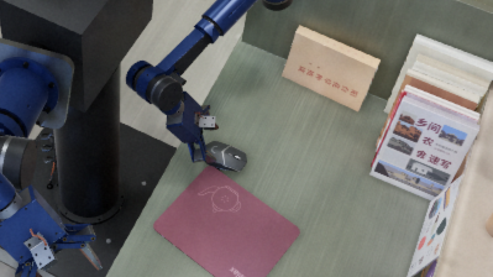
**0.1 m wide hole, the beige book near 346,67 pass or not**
no

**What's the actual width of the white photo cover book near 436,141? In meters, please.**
0.17 m

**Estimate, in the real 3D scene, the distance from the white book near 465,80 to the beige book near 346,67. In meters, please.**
0.28 m

